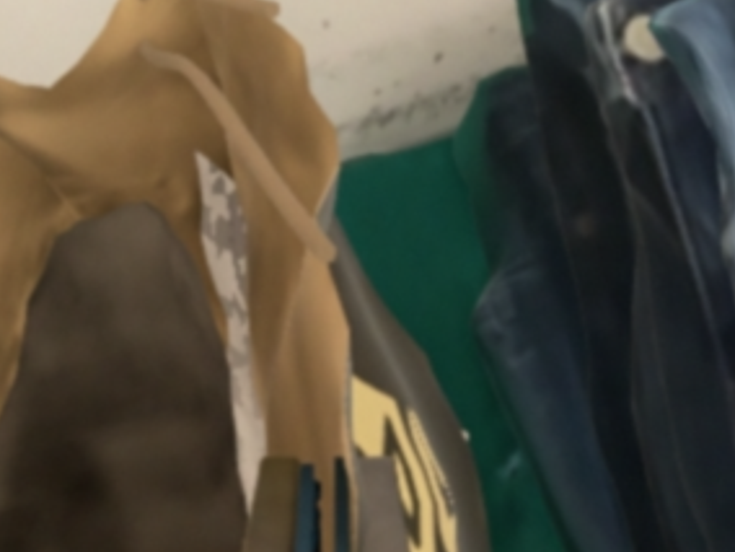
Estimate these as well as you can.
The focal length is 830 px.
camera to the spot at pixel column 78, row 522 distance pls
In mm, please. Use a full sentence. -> Looking through the camera, the spot at pixel column 78, row 522 is about 185 millimetres away.
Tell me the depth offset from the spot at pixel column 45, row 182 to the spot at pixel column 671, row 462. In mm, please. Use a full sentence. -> Compared with the spot at pixel column 45, row 182, the spot at pixel column 671, row 462 is farther from the lens by 44 millimetres.
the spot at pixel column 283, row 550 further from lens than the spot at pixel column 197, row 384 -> no
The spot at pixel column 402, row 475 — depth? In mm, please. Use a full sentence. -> The distance from the camera to the spot at pixel column 402, row 475 is 228 millimetres.
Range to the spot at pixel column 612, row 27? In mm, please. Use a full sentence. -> The image puts the spot at pixel column 612, row 27 at a depth of 272 millimetres.
